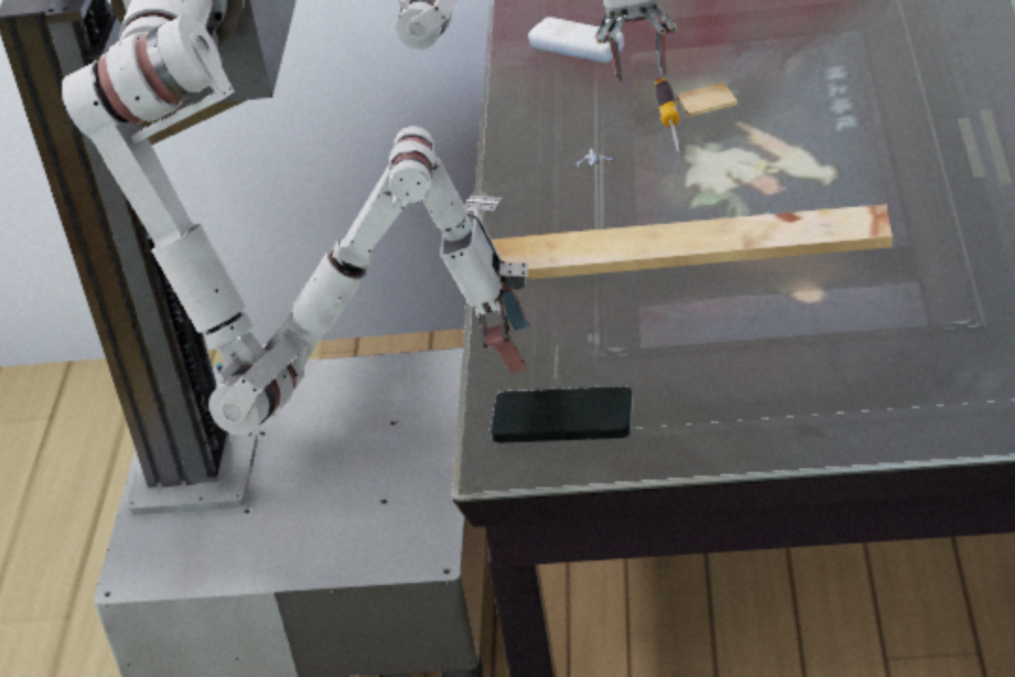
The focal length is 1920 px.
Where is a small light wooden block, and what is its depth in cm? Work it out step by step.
Location: (687, 100)
Edge pixels: (682, 105), (731, 93)
Apparent span = √((731 − 682)² + (105 − 93)²) = 50 px
Actual span ≈ 7.8 cm
Depth = focal length × actual span ÷ apparent span = 1920 × 7.8 ÷ 50 = 299.5 cm
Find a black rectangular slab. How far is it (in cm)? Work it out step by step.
Location: (562, 409)
Edge pixels: (492, 417), (631, 412)
Apparent span = √((631 − 492)² + (417 − 412)²) = 139 px
Actual span ≈ 17.4 cm
Depth = focal length × actual span ÷ apparent span = 1920 × 17.4 ÷ 139 = 240.3 cm
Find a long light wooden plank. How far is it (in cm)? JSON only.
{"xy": [677, 237], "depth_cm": 266.3}
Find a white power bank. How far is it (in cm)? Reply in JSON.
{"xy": [574, 36], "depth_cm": 312.6}
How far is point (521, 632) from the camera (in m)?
2.528
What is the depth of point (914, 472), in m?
2.270
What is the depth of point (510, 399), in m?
2.439
